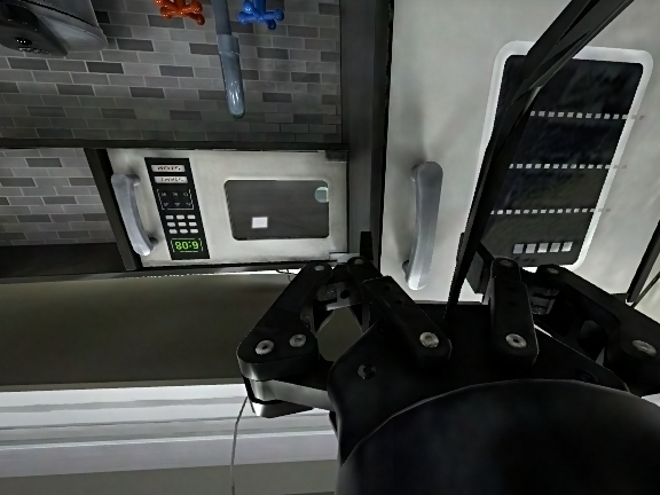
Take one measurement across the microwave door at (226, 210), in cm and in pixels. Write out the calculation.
Physical size ≈ 15.0 cm
Edge pixels: (226, 150), (226, 263)
Apparent size = 263 − 150 = 113 px
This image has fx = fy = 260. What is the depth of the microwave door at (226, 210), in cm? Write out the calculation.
Distance = focal length × physical size ÷ apparent size = 260 × 15.0 ÷ 113 = 34.5 cm
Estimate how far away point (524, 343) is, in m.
0.07
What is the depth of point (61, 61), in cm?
35.2
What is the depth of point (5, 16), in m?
0.22
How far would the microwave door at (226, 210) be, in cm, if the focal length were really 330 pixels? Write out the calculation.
Distance = focal length × physical size ÷ apparent size = 330 × 15.0 ÷ 113 = 43.8 cm
